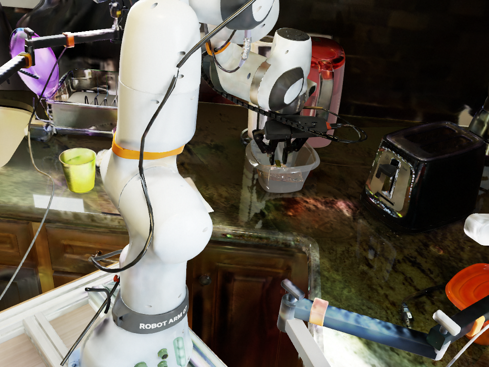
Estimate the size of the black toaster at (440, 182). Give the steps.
Actual span ≈ 26.2 cm
Edge pixels: (374, 157), (477, 196)
Span in pixels = sqrt((477 - 374)^2 + (196 - 157)^2) = 110 px
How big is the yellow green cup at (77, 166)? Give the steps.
Actual span ≈ 10.7 cm
Edge pixels: (77, 147), (77, 192)
Span in pixels = 192 - 147 = 45 px
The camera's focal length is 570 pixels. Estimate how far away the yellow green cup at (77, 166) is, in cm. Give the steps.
Depth = focal length * actual span / span in pixels = 570 * 10.7 / 45 = 135.5 cm
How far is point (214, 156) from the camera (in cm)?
152.0
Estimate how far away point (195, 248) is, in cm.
79.6
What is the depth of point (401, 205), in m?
1.258
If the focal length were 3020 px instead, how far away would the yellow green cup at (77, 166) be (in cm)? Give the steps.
Depth = focal length * actual span / span in pixels = 3020 * 10.7 / 45 = 718.1 cm
